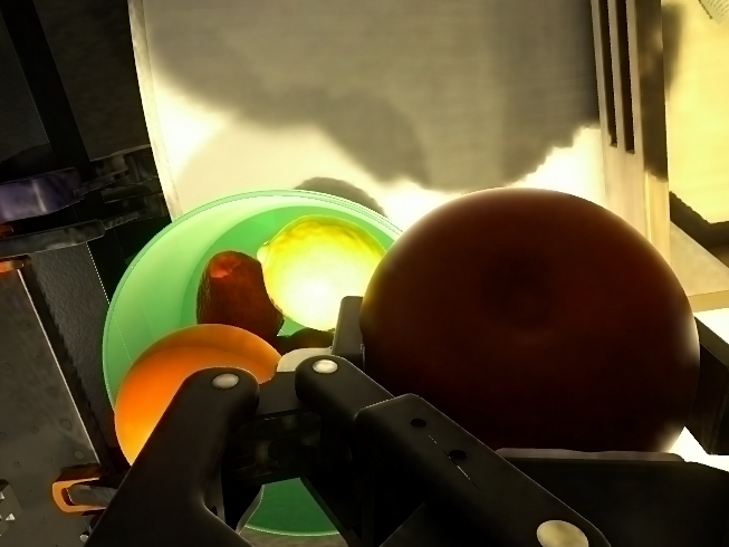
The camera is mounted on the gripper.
### how far between the spot at pixel (308, 19) and the spot at pixel (554, 468)
Report lengths in meters. Number only.
0.233

### What's the depth to the spot at pixel (208, 313)? Report lengths in meters. Number only.
0.264

### What distance separates the spot at pixel (306, 182) from the camera? Report lengths in meters. Number only.
0.289

### What's the as-the-crow-flies distance from the spot at pixel (221, 75) to the spot at pixel (115, 438)? Report lengths in meters. Number only.
0.292

### what is distance of the spot at pixel (597, 404) to the camera
Report lengths in meters. Number only.
0.105

### How far from the camera would you say the spot at pixel (308, 19) is? Report lengths in meters. Number only.
0.264

